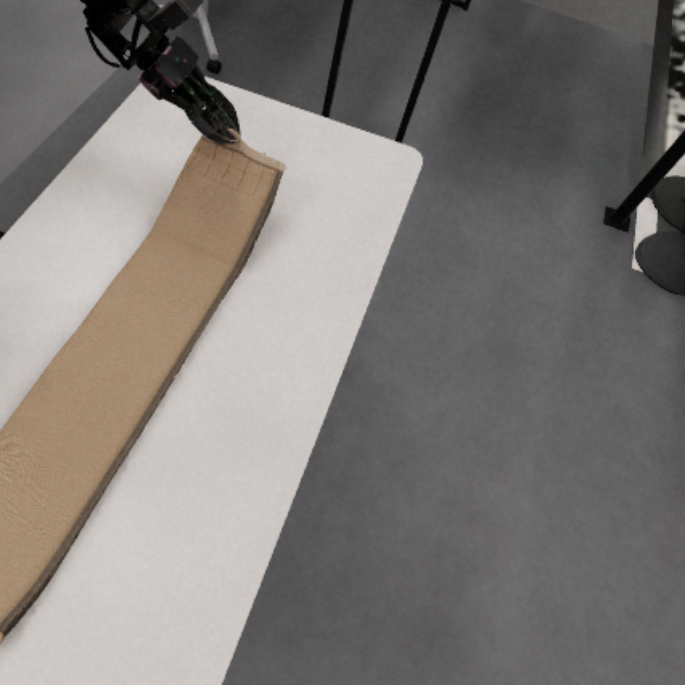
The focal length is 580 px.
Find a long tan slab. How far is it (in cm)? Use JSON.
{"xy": [198, 243], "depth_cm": 96.7}
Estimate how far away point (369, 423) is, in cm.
170.1
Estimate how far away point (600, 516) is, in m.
1.63
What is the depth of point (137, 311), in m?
0.89
